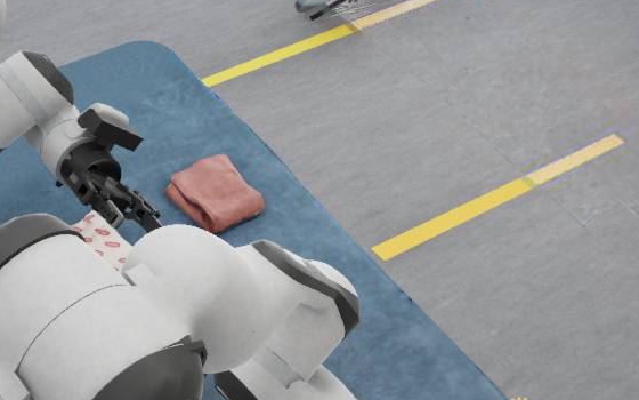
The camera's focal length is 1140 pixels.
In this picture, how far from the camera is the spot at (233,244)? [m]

1.82

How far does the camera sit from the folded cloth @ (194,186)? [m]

1.88

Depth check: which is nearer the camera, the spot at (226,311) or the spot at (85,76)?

spot at (226,311)

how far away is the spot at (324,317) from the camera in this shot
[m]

1.20

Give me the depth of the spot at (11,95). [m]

1.57

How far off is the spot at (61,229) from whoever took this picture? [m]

0.88

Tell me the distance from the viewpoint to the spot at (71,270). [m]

0.85

